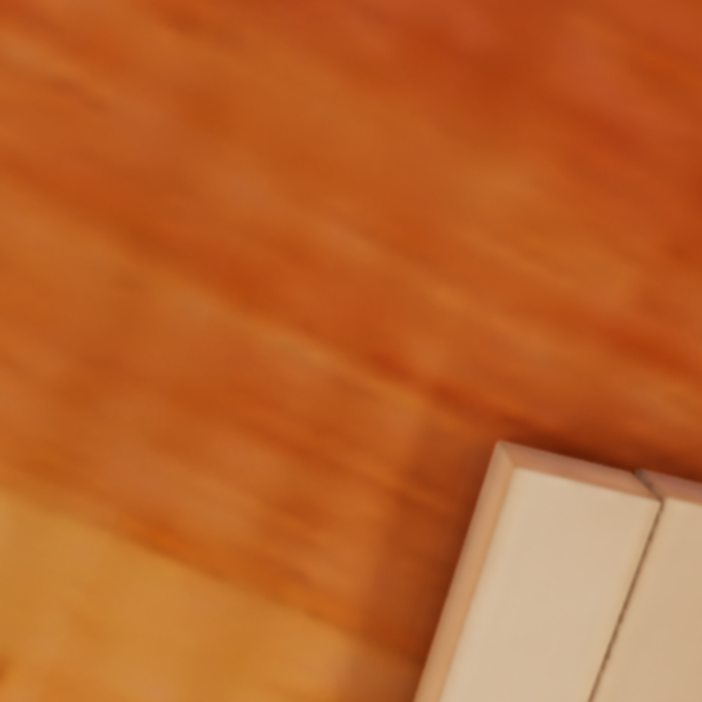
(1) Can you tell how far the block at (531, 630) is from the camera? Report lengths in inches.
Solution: 6.4in
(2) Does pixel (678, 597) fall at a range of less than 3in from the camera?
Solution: no
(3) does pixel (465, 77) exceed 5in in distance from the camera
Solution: yes
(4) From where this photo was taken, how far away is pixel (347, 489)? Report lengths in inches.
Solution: 6.7in
